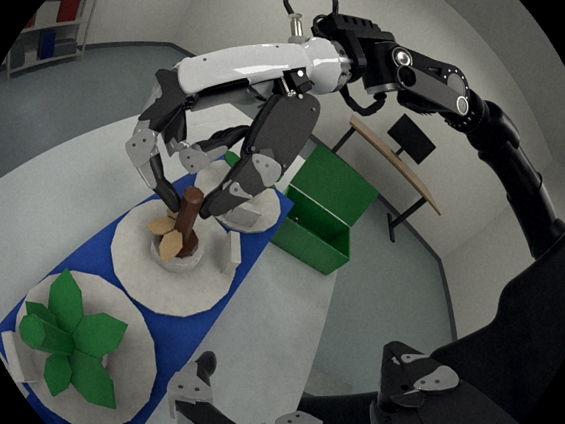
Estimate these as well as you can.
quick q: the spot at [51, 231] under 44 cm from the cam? Yes
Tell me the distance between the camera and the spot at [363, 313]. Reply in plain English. The depth of the spot at [363, 313] is 148.0 cm.
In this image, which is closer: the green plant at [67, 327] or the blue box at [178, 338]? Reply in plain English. Of the green plant at [67, 327] and the blue box at [178, 338], the camera is closer to the green plant.
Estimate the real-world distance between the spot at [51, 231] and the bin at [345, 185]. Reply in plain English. As the crow flies, the spot at [51, 231] to the bin at [345, 185] is 51.5 cm.
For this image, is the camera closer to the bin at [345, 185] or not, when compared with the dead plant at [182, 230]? No
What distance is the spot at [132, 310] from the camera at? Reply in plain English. Along the camera's viewing axis, the spot at [132, 310] is 11.0 cm out.
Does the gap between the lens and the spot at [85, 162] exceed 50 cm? No
